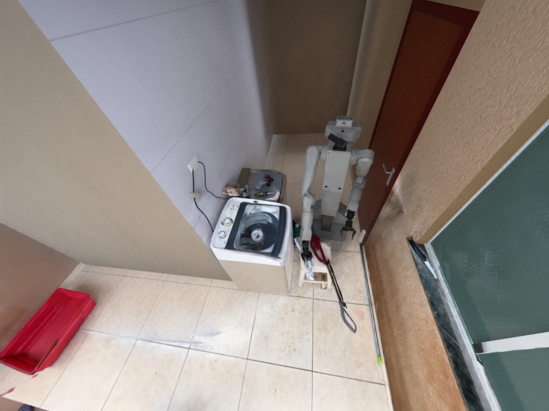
How long would a straight line from the grey mop pole seen at [378, 358] to the dark window sill seen at [468, 377] be? Give it in centimetres. Round it. Don't use digits. -> one hundred nine centimetres
Need depth of the dark window sill seen at [468, 377] from the camera. Give it in centimetres. Round it. Don't use digits. -> eighty-six centimetres
Quick one: depth of the grey mop pole seen at [378, 358]? Give it in centimetres. Round it. Don't use digits. -> one hundred seventy-five centimetres
Estimate how far from the lens the washing machine seen at [280, 272] is. Give it in centimetres. Round it. Don't use digits. -> one hundred seventy centimetres
What's the depth to point [205, 134]? Give it in centimetres. Round it. Don't use digits. -> one hundred sixty-four centimetres
